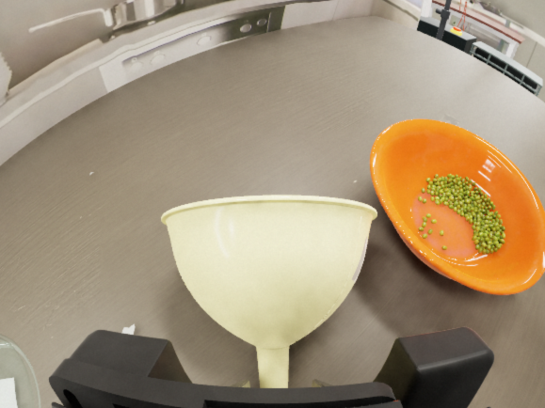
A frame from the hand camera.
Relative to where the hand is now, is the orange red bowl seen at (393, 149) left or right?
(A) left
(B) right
B

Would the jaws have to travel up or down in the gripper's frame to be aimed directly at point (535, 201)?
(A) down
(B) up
B

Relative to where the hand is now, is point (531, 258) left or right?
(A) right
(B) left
A

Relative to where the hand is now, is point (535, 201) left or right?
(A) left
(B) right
B

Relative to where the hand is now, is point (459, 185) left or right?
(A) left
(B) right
B

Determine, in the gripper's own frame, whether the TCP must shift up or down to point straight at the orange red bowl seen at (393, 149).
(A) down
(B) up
B

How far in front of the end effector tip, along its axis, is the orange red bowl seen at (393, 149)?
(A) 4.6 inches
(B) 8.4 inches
A

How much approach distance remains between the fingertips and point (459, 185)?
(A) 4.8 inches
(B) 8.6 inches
A

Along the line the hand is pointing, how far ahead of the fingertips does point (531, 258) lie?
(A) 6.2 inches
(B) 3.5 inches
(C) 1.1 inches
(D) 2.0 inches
C

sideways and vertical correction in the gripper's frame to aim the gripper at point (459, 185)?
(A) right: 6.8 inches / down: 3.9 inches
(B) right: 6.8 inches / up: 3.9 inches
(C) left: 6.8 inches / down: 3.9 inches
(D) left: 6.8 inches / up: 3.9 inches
B

